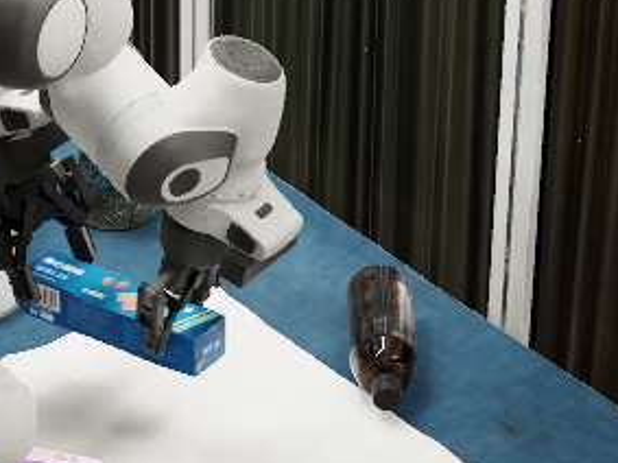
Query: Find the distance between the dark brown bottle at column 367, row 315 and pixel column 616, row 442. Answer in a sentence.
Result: That's roughly 28 cm.
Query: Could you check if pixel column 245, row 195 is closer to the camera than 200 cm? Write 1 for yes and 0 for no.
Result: 0
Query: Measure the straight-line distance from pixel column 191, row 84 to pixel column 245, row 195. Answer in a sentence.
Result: I get 14 cm.
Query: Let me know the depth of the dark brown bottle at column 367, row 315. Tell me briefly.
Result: 361 cm or so.
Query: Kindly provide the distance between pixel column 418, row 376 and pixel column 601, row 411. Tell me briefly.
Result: Straight line: 19 cm.
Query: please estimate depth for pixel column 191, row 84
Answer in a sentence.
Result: I'd say 324 cm.
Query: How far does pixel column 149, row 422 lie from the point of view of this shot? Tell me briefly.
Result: 354 cm.
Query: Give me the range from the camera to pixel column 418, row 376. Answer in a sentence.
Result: Pixel column 418, row 376 sits about 364 cm away.
